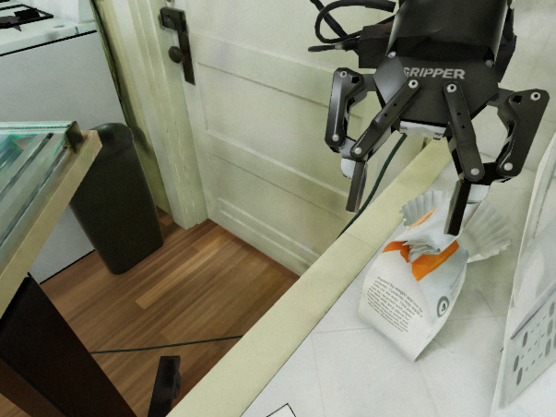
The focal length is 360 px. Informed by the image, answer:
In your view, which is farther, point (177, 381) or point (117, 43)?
point (117, 43)

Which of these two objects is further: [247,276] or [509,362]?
[247,276]

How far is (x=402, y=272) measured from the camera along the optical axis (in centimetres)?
34.8

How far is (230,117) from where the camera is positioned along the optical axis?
1330 millimetres

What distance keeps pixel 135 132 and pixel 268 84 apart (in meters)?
0.81

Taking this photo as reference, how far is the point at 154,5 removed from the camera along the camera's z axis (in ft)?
3.87

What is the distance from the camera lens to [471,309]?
423mm

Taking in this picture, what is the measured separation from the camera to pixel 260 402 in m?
0.35

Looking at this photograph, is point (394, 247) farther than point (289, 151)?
No

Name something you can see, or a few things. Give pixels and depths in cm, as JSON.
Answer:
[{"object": "coffee bag", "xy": [417, 291], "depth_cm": 33.8}]

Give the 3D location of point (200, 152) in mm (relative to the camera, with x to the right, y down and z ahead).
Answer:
(-334, -241, 1574)

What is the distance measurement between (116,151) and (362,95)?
1.22m

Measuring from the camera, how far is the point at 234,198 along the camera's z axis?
5.313 feet

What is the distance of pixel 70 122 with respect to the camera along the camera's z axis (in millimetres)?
556

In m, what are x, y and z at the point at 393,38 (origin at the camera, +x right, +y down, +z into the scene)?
(0.082, -0.121, 0.258)

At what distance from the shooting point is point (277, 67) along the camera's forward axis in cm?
105.2

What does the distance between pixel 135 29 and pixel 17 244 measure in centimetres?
99.6

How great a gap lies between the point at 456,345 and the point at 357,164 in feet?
0.86
